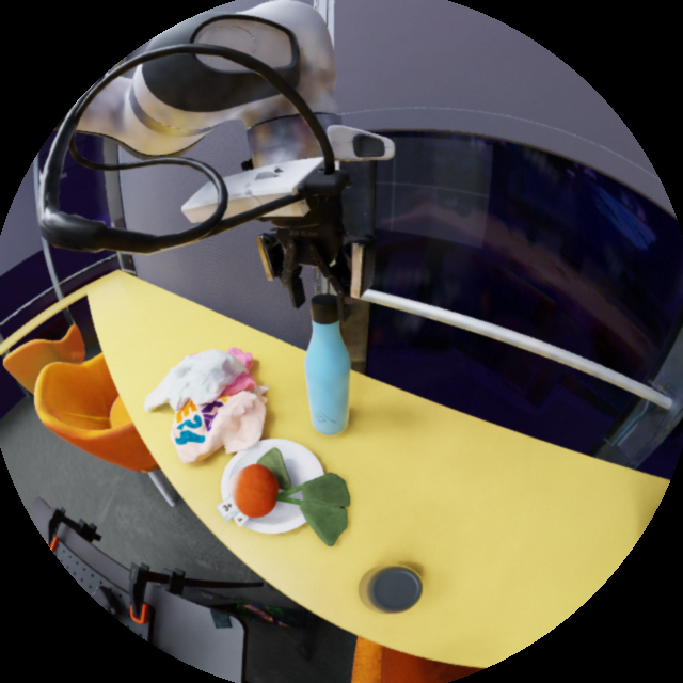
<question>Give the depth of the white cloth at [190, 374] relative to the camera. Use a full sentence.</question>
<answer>By my estimate, the white cloth at [190, 374] is 17.0 inches from the camera.</answer>
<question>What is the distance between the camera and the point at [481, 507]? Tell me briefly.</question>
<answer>The depth of the point at [481, 507] is 11.5 inches.</answer>
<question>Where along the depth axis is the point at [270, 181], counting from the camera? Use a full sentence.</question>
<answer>Seen from the camera, the point at [270, 181] lies at a depth of 4.6 inches.</answer>
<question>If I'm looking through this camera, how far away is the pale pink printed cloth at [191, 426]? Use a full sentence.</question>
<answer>In camera coordinates, the pale pink printed cloth at [191, 426] has a depth of 15.8 inches.</answer>
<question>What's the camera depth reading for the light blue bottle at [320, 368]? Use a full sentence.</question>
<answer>The camera sees the light blue bottle at [320, 368] at a depth of 13.3 inches.</answer>
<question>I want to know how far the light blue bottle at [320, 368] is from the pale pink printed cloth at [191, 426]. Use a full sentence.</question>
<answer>The straight-line distance between the light blue bottle at [320, 368] and the pale pink printed cloth at [191, 426] is 11.9 inches.</answer>
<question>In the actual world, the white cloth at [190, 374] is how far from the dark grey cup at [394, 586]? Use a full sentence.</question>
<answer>The distance of the white cloth at [190, 374] from the dark grey cup at [394, 586] is about 19.4 inches.</answer>
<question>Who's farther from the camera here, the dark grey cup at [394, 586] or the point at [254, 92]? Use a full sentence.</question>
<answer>Of the dark grey cup at [394, 586] and the point at [254, 92], the one farther from the camera is the dark grey cup at [394, 586].</answer>
